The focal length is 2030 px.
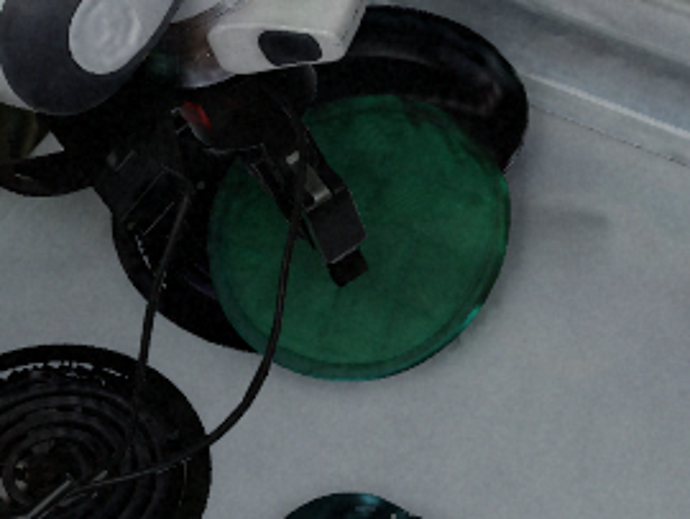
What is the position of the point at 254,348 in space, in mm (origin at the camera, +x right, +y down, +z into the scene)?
(-56, 55, 1268)

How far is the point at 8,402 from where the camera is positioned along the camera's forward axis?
1.246 m

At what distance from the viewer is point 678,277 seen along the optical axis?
4.346ft

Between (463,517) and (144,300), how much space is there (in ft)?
0.839

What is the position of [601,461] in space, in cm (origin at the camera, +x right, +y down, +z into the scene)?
(15.5, 12.2, 123.1)

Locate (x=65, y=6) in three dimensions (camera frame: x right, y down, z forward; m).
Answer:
(-0.127, -0.115, 0.923)

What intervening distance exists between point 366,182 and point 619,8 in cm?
19.6

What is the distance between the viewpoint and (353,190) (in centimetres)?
130.1

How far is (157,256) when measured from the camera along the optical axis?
1345mm

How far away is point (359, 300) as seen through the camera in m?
1.276

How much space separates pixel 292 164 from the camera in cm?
110.3

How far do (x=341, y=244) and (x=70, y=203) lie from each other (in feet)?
0.982

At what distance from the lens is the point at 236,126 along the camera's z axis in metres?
1.081

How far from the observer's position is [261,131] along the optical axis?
1085 mm

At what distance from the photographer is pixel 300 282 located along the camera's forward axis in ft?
4.198
